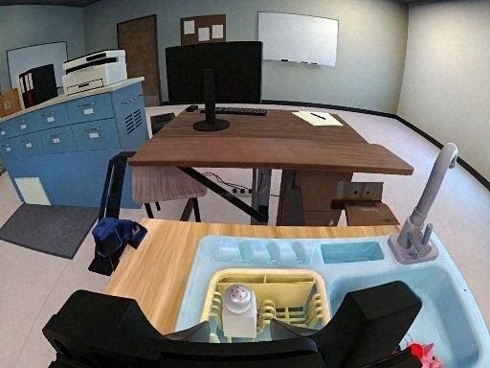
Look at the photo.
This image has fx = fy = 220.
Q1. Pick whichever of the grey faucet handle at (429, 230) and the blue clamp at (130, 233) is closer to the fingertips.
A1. the grey faucet handle

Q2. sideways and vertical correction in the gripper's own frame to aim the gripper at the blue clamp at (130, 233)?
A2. left: 7.8 inches / down: 2.3 inches

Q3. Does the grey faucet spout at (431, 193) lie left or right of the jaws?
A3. right

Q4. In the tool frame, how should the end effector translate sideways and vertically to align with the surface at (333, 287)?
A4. right: 4.6 inches / down: 2.1 inches

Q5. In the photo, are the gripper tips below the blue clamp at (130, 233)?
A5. yes

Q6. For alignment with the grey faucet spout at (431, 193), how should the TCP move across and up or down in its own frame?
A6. right: 9.3 inches / up: 2.6 inches

